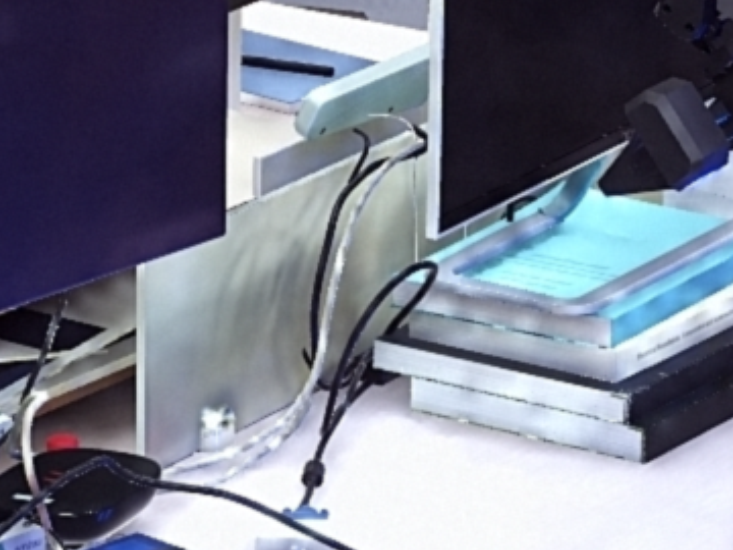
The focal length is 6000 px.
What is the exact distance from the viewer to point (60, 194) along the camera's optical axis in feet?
11.858

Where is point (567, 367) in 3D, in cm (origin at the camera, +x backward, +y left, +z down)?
(-414.1, -13.8, 6.4)

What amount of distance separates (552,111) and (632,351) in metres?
0.175

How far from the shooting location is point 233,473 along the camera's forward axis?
13.316 ft

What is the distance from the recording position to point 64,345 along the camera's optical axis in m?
4.086

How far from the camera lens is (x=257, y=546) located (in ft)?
12.836

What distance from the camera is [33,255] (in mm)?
3607

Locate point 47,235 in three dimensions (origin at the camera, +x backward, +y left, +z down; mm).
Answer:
(-3614, 192, -24)

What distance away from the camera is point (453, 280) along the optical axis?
4.153m

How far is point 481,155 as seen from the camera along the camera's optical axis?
4.035 m

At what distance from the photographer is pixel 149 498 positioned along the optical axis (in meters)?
3.948

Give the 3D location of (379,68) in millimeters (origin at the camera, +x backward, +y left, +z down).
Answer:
(-4282, -9, -147)

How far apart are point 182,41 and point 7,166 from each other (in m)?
0.163

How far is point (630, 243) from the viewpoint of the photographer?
4.274m
